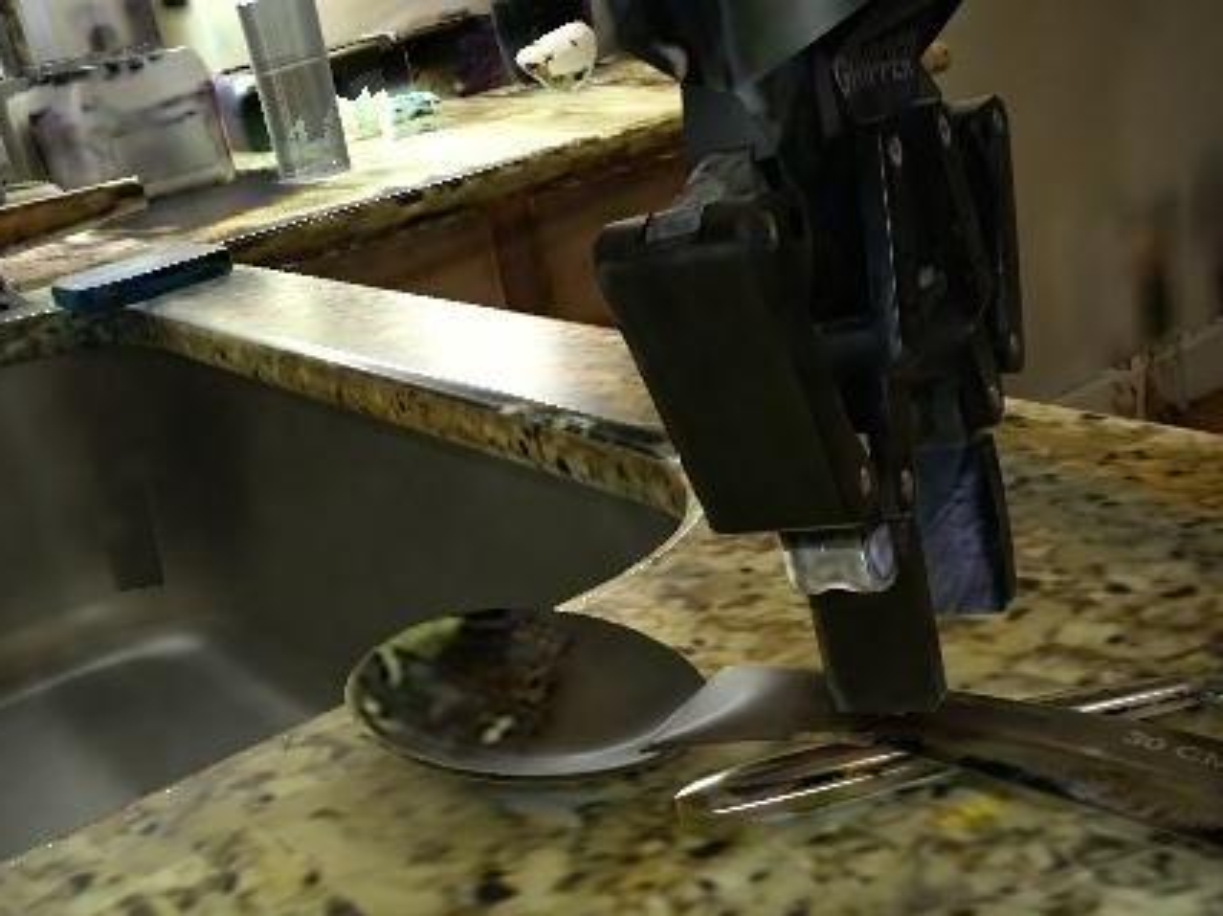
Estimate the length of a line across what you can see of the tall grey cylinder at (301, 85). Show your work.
Actual size ≈ 7.1 cm
Endpoints: (258, 95), (332, 79)
Apparent size = √((332 - 258)² + (95 - 79)²) = 76 px
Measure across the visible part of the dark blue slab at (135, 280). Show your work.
Actual size ≈ 12.4 cm
Endpoints: (54, 303), (231, 254)
Apparent size = √((231 - 54)² + (303 - 254)²) = 184 px
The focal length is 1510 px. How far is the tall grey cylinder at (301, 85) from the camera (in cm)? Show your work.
Distance = focal length · actual size / apparent size = 1510 · 7.1 / 76 = 141.1 cm
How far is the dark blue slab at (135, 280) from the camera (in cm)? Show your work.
Distance = focal length · actual size / apparent size = 1510 · 12.4 / 184 = 101.8 cm
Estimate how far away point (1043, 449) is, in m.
0.484
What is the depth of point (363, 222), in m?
1.260
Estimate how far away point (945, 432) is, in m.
0.309
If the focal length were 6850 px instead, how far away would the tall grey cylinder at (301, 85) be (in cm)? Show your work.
Distance = focal length · actual size / apparent size = 6850 · 7.1 / 76 = 639.9 cm
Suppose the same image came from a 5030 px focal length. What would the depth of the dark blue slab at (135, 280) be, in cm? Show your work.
Distance = focal length · actual size / apparent size = 5030 · 12.4 / 184 = 339.0 cm
